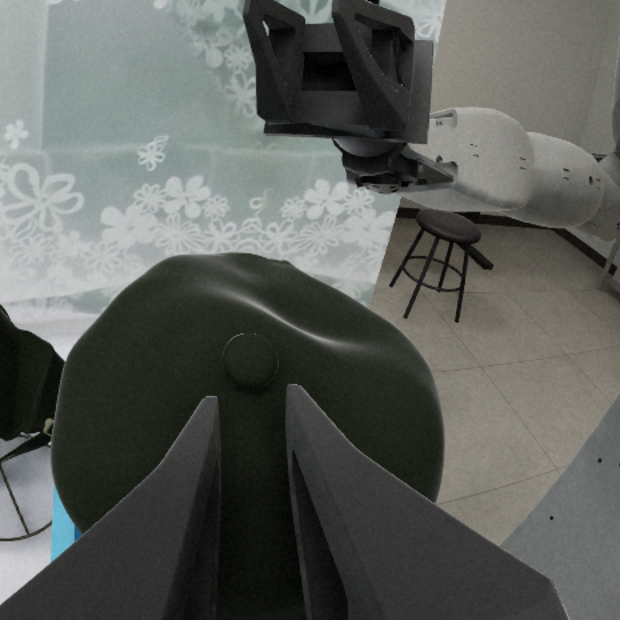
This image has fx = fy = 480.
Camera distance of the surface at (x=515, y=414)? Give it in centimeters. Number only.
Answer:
179.9
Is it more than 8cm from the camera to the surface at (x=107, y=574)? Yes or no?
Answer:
No
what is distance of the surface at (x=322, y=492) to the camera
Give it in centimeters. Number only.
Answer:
6.8
